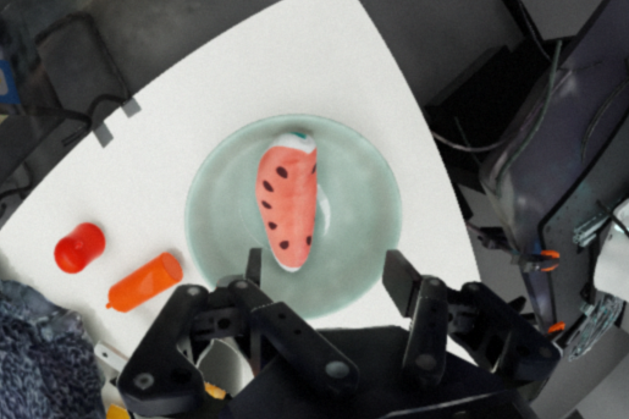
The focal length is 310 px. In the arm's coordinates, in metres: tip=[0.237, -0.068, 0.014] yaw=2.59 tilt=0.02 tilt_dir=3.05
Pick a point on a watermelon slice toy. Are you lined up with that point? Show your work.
Watermelon slice toy: at (281, 213)
Spot straight below the gripper: (304, 212)
Offset right in the picture: about -0.020 m
Offset up in the picture: about 0.000 m
Picture right, in the arm's axes = (cos(yaw), sin(yaw)) = (cos(2.59), sin(2.59)) = (-0.852, 0.524)
Picture up, in the arm's axes = (-sin(yaw), cos(yaw)) = (-0.524, -0.852)
Move = offset right * picture right + offset up * picture up = -0.020 * (-0.852, 0.524) + 0.000 * (-0.524, -0.852) = (0.017, -0.010) m
New position = tip + move = (0.237, -0.068) + (0.017, -0.010) = (0.254, -0.078) m
Distance to move = sqrt(0.017^2 + (-0.010)^2) = 0.01972 m
Lined up (within 0.02 m)? 0.01972 < 0.02, so yes
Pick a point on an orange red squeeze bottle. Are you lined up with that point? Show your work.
Orange red squeeze bottle: at (158, 276)
Spot straight below the gripper: (304, 212)
Offset right in the picture: about -0.141 m
Offset up in the picture: about -0.078 m
Picture right, in the arm's axes = (cos(yaw), sin(yaw)) = (cos(2.59), sin(2.59)) = (-0.852, 0.524)
Picture up, in the arm's axes = (-sin(yaw), cos(yaw)) = (-0.524, -0.852)
Move = offset right * picture right + offset up * picture up = -0.141 * (-0.852, 0.524) + (-0.078) * (-0.524, -0.852) = (0.161, -0.007) m
New position = tip + move = (0.237, -0.068) + (0.161, -0.007) = (0.398, -0.075) m
Distance to move = sqrt(0.161^2 + (-0.007)^2) = 0.161 m
Lined up (within 0.02 m)? 0.161 >= 0.02, so no
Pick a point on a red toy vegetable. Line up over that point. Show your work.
Red toy vegetable: at (75, 254)
Spot straight below the gripper: (304, 212)
Offset right in the picture: about -0.224 m
Offset up in the picture: about -0.048 m
Picture right, in the arm's axes = (cos(yaw), sin(yaw)) = (cos(2.59), sin(2.59)) = (-0.852, 0.524)
Picture up, in the arm's axes = (-sin(yaw), cos(yaw)) = (-0.524, -0.852)
Move = offset right * picture right + offset up * picture up = -0.224 * (-0.852, 0.524) + (-0.048) * (-0.524, -0.852) = (0.216, -0.076) m
New position = tip + move = (0.237, -0.068) + (0.216, -0.076) = (0.453, -0.144) m
Distance to move = sqrt(0.216^2 + (-0.076)^2) = 0.229 m
Lined up already (within 0.02 m)? 0.229 >= 0.02, so no
